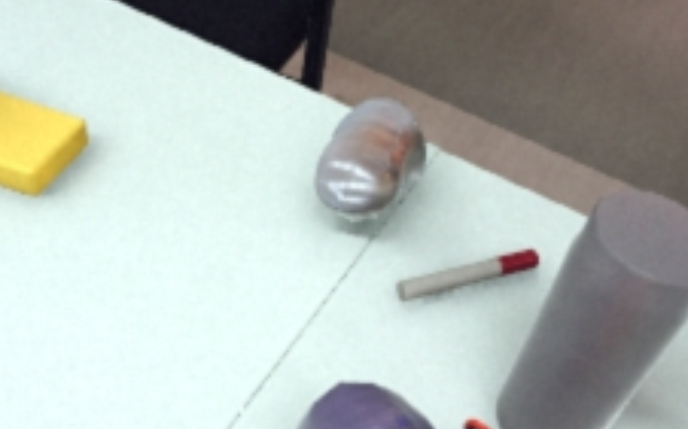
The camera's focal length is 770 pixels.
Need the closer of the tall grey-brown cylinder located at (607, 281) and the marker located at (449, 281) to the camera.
the tall grey-brown cylinder
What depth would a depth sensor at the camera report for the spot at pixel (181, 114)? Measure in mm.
around 675 millimeters
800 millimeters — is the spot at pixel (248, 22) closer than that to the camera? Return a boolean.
false
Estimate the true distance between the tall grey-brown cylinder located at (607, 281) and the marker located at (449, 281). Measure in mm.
around 199 millimeters
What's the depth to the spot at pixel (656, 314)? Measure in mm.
around 366 millimeters
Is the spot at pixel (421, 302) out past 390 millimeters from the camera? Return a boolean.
true
